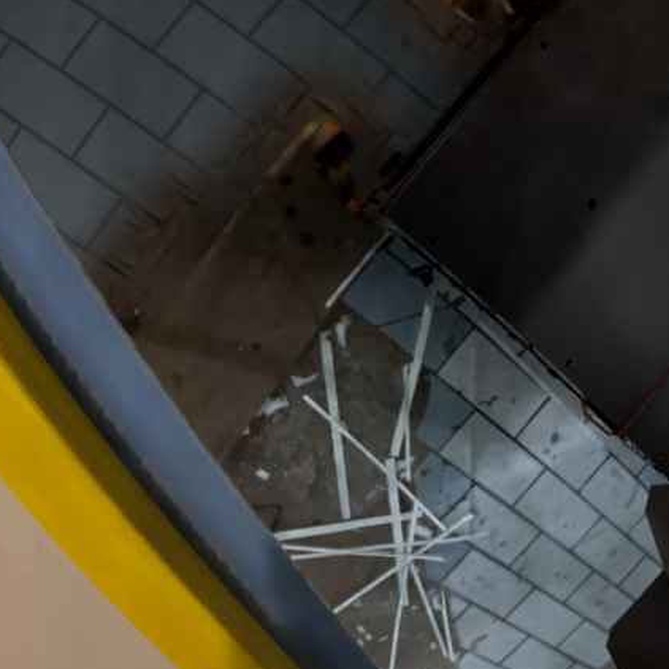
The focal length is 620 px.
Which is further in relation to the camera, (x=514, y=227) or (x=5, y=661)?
(x=514, y=227)

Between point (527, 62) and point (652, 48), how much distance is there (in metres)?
0.18

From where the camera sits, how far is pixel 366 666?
0.16m

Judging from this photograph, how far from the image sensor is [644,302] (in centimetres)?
70.4

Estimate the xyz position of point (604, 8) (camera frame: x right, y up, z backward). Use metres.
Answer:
(0.304, 0.380, -0.600)

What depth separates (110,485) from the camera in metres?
0.12

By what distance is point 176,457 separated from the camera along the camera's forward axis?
0.445ft

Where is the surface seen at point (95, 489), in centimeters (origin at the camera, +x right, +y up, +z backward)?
(-4.8, -3.0, -11.6)

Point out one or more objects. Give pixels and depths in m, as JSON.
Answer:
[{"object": "white strips", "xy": [392, 519], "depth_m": 1.122}]

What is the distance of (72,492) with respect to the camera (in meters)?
0.12

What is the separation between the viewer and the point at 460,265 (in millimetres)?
654

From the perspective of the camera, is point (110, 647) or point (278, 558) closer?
point (110, 647)

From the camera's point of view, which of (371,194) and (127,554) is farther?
(371,194)

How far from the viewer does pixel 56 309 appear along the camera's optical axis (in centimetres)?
12.2

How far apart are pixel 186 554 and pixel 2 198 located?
90 mm

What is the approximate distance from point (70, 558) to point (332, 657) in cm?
8.2

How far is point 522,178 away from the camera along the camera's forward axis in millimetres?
639
